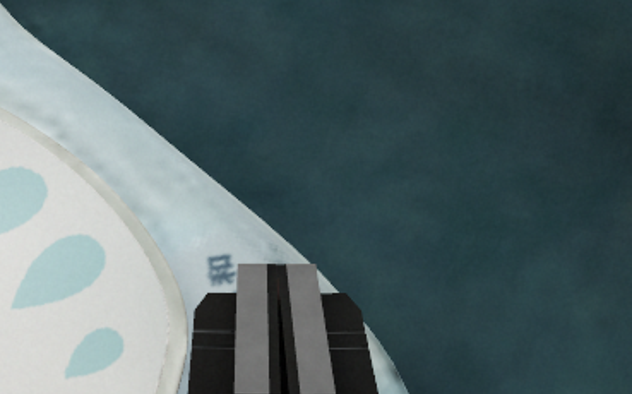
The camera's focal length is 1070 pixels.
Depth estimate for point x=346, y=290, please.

Depth: 28.3 centimetres.

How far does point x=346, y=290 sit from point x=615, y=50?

I get 10.9 centimetres.

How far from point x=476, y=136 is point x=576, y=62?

Roughly 3.9 centimetres in a straight line.

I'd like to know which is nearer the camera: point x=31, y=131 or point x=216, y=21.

Point x=31, y=131.

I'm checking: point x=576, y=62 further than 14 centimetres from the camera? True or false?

true

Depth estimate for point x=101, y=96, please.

The camera is 24.3 centimetres from point x=101, y=96.

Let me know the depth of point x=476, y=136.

About 30.3 centimetres from the camera.

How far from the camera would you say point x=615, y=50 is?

31.6 centimetres from the camera.

